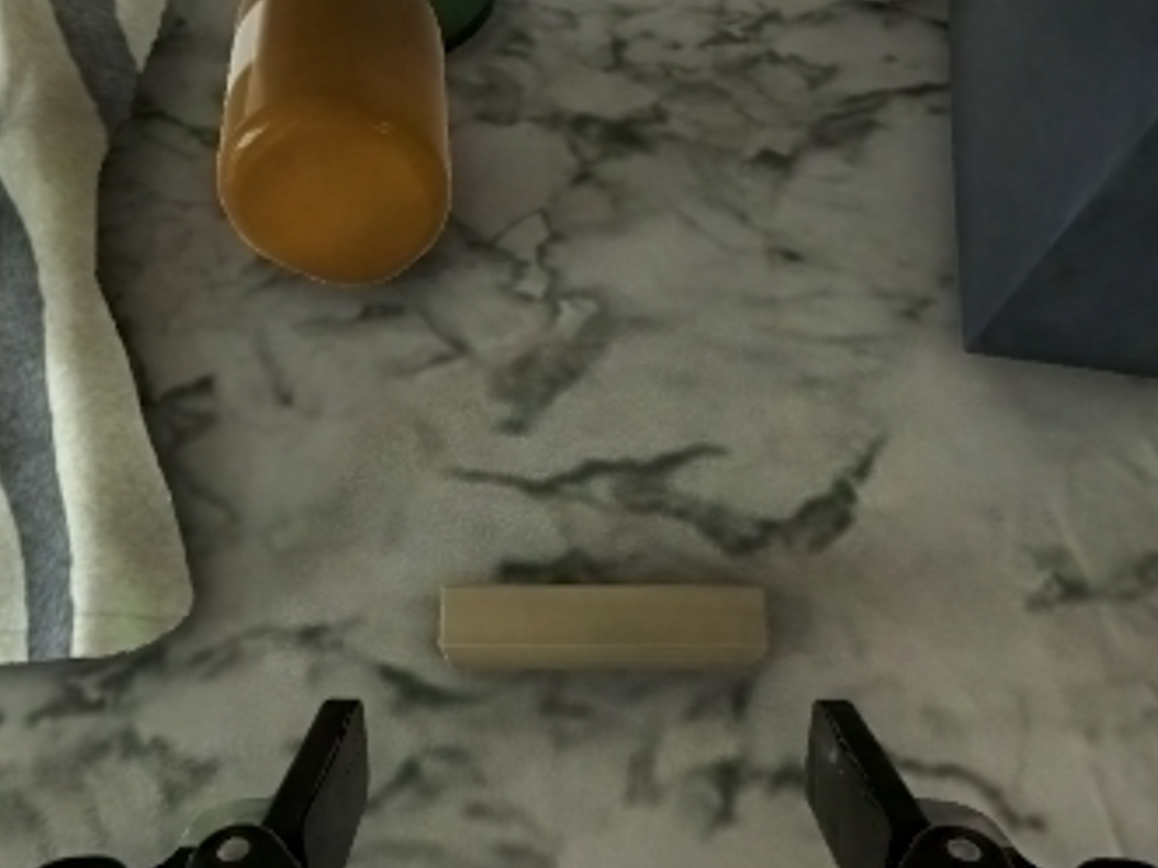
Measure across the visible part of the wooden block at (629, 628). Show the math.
Real span ~ 7.5 cm
Opposite edges: (441, 628), (769, 628)
Apparent span = 769 - 441 = 328 px
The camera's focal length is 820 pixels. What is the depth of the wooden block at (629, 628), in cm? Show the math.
Depth = focal length * real span / apparent span = 820 * 7.5 / 328 = 18.8 cm
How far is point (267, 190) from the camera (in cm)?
21.3
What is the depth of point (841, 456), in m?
0.233
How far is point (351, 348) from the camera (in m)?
0.248
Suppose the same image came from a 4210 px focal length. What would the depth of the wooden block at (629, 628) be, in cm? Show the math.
Depth = focal length * real span / apparent span = 4210 * 7.5 / 328 = 96.3 cm
